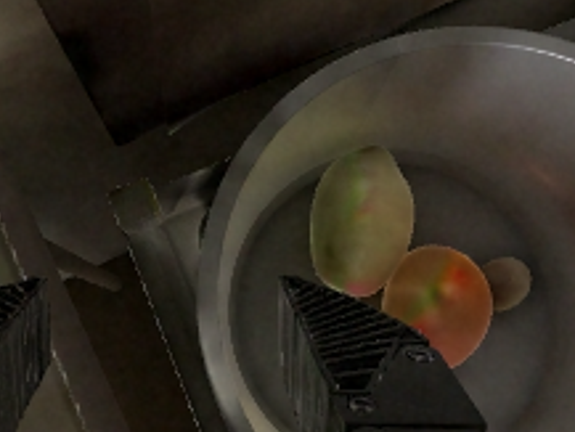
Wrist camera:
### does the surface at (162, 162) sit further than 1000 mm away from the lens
Nope

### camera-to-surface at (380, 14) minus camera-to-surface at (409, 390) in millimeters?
258 mm

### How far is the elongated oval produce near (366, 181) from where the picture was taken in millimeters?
289 mm

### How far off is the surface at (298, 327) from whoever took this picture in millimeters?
144 mm

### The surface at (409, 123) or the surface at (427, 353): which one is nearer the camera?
The surface at (427, 353)

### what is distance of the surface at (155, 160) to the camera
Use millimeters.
737 mm

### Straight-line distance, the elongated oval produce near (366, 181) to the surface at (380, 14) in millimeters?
134 mm

